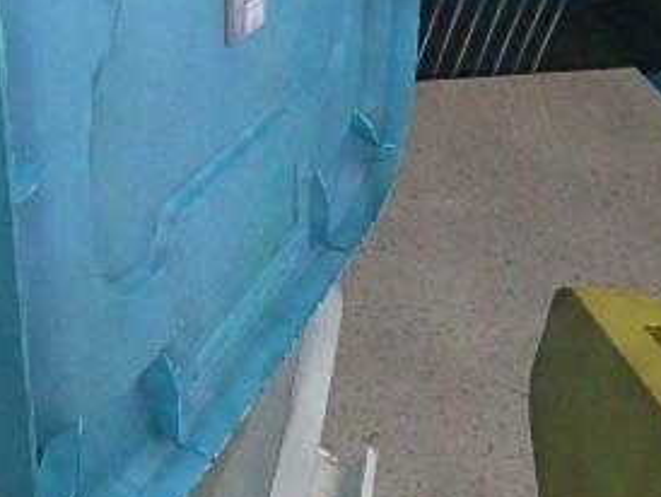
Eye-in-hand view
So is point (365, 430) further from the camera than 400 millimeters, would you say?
yes
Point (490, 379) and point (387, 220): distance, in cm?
12.9 centimeters
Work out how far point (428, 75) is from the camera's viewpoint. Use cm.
88.9 centimeters
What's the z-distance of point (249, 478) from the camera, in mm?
421 millimeters
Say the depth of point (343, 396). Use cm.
64.0 centimeters
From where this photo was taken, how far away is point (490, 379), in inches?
26.8 inches
